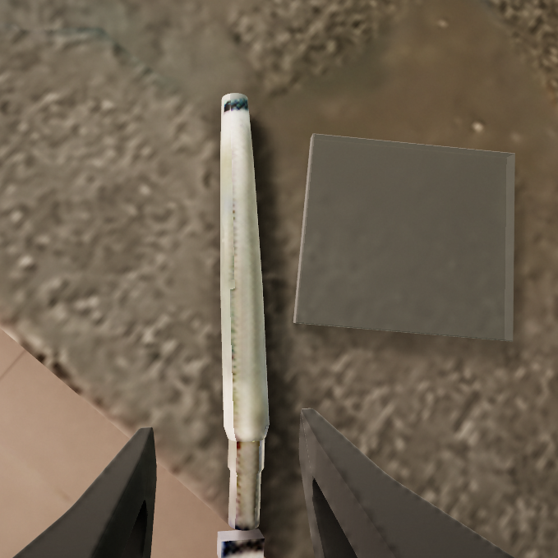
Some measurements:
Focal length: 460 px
Aligning the claw with the glass square seen at <440, 221> in the gripper's own frame takes 2.7 inches to the right and 1.4 inches up.
Along its own axes, the gripper should go toward the surface at <244, 445> by 0.2 inches to the right and 0.6 inches down.
Centering the claw on the surface at <2, 298> means moving it 2.7 inches to the left and 0.6 inches up.
The glass square seen at <440, 221> lies ahead of the gripper tips, along the gripper axis, by 2.0 inches.
